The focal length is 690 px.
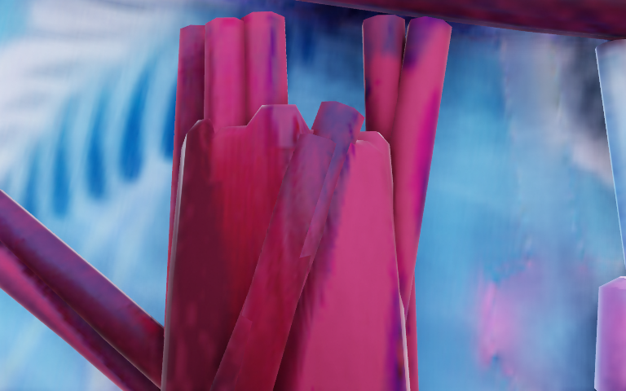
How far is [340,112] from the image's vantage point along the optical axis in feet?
0.342

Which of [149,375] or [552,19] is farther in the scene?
[552,19]

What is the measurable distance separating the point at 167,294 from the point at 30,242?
0.026 meters

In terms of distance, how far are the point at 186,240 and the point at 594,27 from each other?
0.290 feet

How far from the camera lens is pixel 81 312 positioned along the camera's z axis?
11.2 centimetres

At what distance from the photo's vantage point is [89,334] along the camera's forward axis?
0.112 metres

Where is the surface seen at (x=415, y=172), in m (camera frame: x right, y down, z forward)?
(0.016, -0.004, 0.110)

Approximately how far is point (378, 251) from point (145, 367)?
0.041m

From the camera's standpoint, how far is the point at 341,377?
0.098m

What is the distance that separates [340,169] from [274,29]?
0.025m

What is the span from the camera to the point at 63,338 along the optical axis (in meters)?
0.114

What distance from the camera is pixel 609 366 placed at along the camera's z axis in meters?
0.130

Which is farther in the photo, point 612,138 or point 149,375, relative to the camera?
point 612,138

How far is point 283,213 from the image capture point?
99 mm

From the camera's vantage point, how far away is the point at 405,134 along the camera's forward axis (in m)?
0.111

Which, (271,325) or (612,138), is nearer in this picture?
(271,325)

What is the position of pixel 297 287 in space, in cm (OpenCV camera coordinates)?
(-0.2, 1.3, 9.8)

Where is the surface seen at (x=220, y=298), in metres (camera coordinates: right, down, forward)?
(-0.013, 0.015, 0.100)

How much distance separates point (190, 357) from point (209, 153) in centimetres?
3.0

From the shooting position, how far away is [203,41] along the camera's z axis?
115 mm
